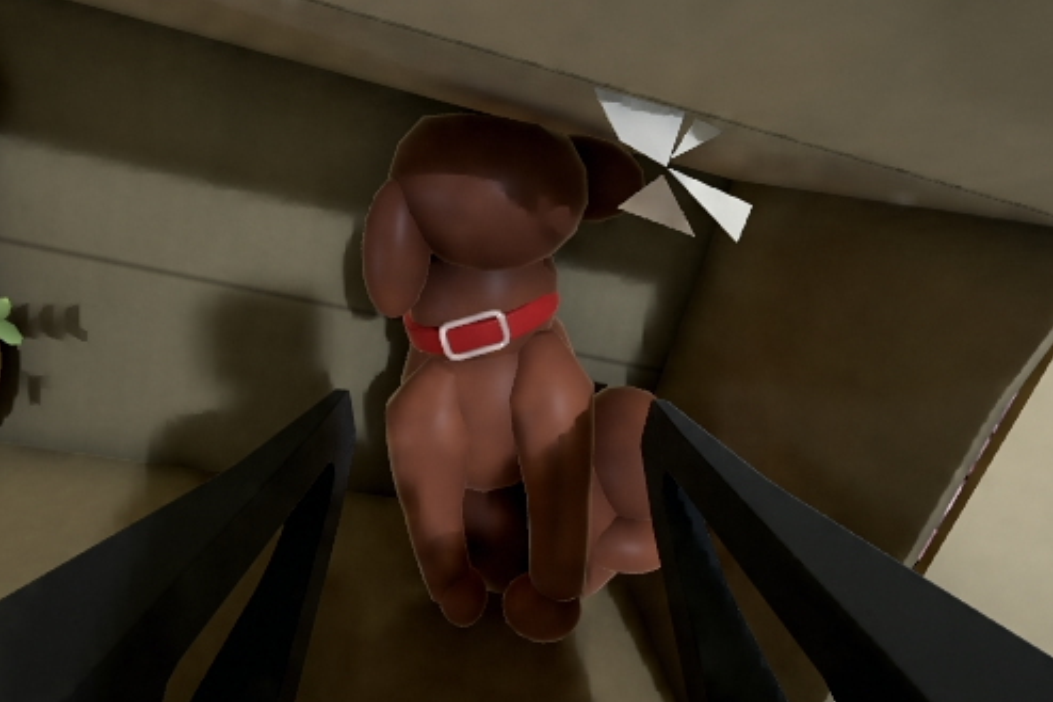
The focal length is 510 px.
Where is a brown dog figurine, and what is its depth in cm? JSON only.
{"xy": [570, 493], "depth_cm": 12.1}
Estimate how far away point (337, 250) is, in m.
0.163
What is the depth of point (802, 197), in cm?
13.5
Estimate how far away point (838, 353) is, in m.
0.114
